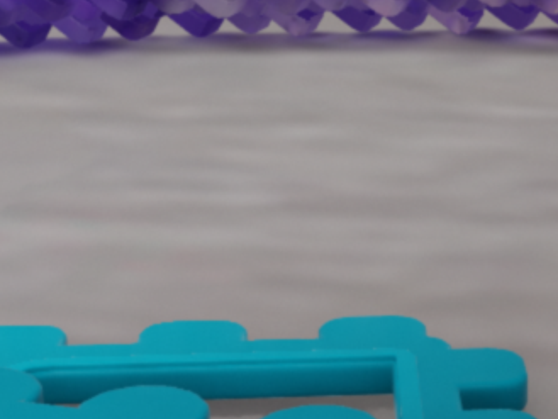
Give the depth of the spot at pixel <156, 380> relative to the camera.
Approx. 17.2 cm.
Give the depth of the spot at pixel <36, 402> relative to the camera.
Approx. 15.5 cm.
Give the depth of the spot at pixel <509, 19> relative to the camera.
Approx. 27.9 cm.
